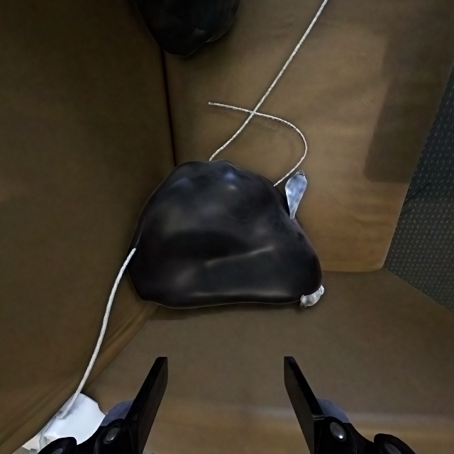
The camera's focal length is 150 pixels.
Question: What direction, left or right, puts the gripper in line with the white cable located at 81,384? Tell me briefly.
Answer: Left, no doubt.

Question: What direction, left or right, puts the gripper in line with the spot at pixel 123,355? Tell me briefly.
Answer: Left, no doubt.

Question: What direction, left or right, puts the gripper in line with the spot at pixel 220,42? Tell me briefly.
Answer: Left, no doubt.

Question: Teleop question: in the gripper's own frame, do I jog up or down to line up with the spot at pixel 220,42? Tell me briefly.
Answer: Move the gripper up.

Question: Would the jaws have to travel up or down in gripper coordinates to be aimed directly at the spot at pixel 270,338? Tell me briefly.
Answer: Go down.

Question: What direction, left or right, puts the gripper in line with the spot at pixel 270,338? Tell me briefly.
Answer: Right, no doubt.

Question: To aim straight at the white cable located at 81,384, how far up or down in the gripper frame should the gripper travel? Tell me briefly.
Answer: Moving 53 mm down aligns it.

